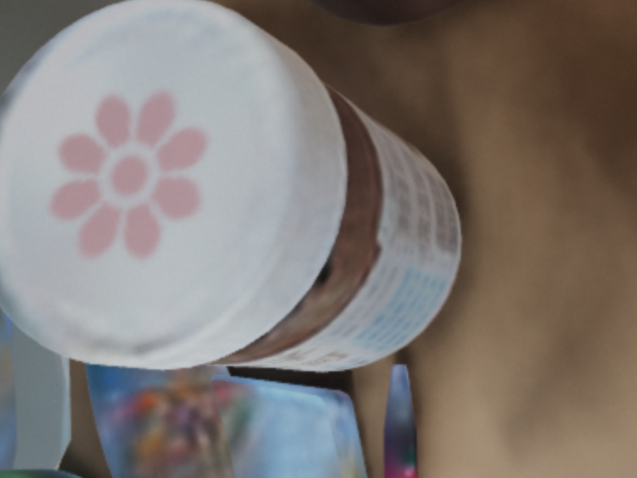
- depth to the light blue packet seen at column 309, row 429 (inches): 10.6
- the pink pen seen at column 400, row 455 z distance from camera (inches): 10.3
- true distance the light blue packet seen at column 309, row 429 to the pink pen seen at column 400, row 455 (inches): 1.1
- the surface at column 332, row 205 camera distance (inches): 7.5
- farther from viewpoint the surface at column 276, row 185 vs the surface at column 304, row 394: surface at column 304, row 394
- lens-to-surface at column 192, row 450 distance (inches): 10.8
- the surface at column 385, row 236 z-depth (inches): 8.5
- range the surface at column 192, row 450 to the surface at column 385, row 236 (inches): 3.9
